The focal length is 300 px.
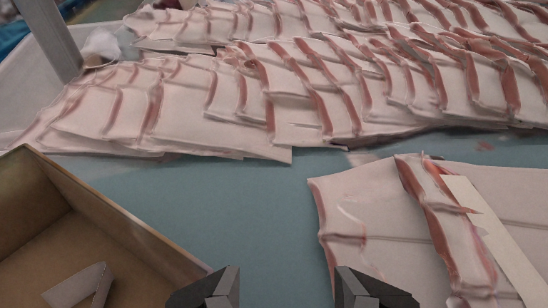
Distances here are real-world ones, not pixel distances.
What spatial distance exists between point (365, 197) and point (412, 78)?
0.243m

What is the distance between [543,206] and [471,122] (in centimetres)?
18.2

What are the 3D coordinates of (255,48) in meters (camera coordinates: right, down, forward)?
(-0.035, -0.204, 0.580)

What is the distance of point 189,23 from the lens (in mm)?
753

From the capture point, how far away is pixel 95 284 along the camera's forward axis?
1.009ft

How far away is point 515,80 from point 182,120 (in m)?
0.512

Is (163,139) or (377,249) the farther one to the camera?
(163,139)

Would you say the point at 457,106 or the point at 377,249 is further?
the point at 457,106

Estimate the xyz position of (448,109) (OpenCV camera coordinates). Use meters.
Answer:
(0.266, -0.068, 0.457)

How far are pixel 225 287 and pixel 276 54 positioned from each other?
0.527 meters

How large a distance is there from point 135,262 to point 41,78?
136.9 cm

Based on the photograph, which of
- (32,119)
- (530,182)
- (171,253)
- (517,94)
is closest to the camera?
(171,253)

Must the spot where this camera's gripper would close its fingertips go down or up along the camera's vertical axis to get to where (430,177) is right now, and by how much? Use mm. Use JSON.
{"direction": "up", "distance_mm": 40}

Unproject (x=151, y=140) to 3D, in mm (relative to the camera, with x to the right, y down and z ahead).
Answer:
(-180, -19, 440)

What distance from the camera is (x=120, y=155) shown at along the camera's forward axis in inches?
18.38

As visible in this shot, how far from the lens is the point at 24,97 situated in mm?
1170

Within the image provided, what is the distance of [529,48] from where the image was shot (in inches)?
22.43

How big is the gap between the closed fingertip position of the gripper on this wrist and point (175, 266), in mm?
138

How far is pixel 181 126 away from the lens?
440mm

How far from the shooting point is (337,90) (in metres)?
0.508

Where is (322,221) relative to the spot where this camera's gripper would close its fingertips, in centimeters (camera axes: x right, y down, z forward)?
(5.1, 1.0, 20.2)

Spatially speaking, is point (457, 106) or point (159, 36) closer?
point (457, 106)

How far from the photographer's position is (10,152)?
311mm

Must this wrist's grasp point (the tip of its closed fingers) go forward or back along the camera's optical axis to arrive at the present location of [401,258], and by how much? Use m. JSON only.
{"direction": "forward", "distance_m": 0.161}

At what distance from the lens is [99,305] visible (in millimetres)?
288

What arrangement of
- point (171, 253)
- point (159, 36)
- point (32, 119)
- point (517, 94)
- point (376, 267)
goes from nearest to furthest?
point (171, 253), point (376, 267), point (517, 94), point (159, 36), point (32, 119)

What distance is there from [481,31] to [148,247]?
809 mm
